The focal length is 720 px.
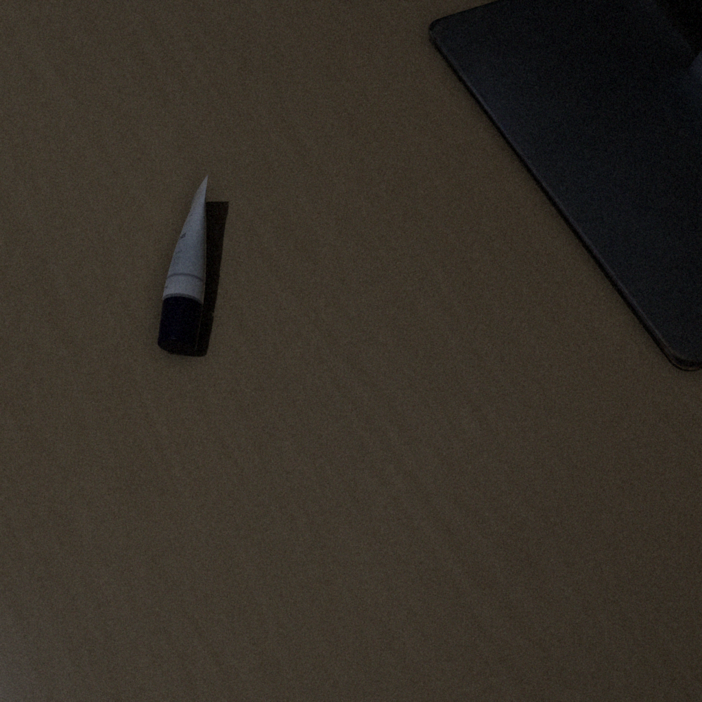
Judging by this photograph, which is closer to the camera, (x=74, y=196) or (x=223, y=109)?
(x=74, y=196)

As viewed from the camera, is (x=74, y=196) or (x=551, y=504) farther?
(x=74, y=196)

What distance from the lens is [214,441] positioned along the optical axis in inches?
12.04

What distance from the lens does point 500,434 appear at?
0.33m

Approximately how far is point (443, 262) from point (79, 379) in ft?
0.59

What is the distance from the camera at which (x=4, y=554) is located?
0.27 meters

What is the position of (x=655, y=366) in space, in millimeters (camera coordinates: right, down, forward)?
(151, 8, 359)

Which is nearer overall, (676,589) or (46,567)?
(46,567)

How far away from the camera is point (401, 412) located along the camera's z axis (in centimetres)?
32.6

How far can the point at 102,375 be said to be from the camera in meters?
0.31

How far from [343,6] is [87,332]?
25.1 cm

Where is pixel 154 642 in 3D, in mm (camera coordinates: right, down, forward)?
(-74, 109, 270)

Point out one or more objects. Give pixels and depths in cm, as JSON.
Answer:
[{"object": "tube", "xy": [187, 267], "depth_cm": 31.5}]

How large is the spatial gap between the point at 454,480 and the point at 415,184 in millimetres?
159

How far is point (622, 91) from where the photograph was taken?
1.407 ft

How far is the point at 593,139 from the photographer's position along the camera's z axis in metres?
0.41

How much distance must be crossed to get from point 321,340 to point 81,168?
0.14 metres

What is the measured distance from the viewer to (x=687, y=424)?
1.144ft
